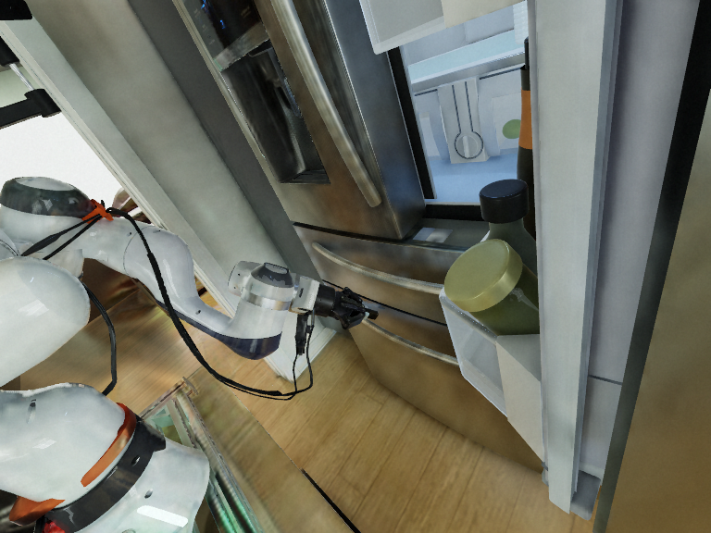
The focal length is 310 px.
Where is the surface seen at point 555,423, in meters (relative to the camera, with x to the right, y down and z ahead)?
(0.108, 0.085, 0.168)

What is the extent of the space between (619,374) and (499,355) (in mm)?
63

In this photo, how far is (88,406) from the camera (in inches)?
14.10

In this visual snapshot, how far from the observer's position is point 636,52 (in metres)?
0.084

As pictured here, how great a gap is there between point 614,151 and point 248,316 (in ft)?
1.852

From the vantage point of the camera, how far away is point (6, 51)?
0.546m

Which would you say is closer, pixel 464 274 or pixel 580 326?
pixel 580 326

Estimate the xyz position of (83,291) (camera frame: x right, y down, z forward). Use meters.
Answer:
(-0.297, 0.028, 0.341)

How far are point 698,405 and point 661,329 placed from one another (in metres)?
0.026

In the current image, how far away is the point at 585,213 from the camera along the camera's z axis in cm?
9.2

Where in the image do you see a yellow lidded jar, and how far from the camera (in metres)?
[497,280], 0.181 metres

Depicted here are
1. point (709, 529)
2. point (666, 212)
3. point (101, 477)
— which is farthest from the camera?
point (101, 477)

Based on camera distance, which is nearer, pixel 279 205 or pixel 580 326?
pixel 580 326

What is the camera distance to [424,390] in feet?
3.542

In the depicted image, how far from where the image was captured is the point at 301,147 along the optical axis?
831mm

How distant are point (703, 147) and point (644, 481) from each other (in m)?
0.122

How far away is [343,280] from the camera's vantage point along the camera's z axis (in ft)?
3.162

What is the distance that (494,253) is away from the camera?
19.8cm
